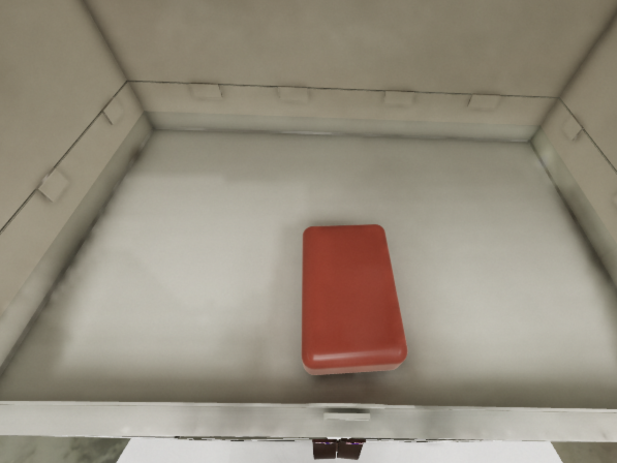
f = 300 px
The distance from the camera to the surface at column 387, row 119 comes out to 320 mm.
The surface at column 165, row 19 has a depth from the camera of 260 mm.
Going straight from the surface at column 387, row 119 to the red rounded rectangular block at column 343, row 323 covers 237 mm.
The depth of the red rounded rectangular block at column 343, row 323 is 186 mm.
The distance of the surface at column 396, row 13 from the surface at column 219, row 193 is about 226 mm.
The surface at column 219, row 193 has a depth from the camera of 300 mm.
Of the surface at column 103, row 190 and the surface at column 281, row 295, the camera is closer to the surface at column 281, row 295.
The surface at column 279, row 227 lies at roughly 273 mm from the camera.
